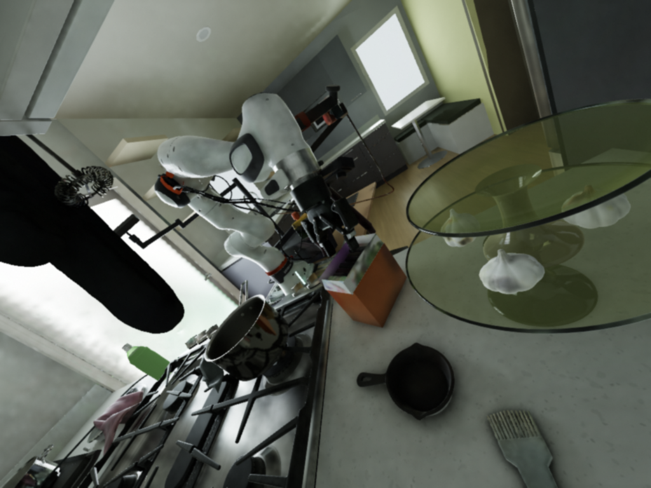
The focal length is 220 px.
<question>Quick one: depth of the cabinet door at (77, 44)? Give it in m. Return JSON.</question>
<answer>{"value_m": 0.159}</answer>
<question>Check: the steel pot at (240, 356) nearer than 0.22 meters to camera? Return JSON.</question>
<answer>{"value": false}</answer>
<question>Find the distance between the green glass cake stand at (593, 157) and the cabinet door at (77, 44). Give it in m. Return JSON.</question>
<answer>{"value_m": 0.407}</answer>
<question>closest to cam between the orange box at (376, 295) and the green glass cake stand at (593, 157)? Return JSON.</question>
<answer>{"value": "green glass cake stand"}</answer>
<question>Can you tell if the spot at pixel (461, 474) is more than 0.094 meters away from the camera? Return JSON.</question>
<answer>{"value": true}</answer>
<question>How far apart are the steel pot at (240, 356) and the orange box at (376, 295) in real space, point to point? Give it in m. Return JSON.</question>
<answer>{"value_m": 0.294}</answer>
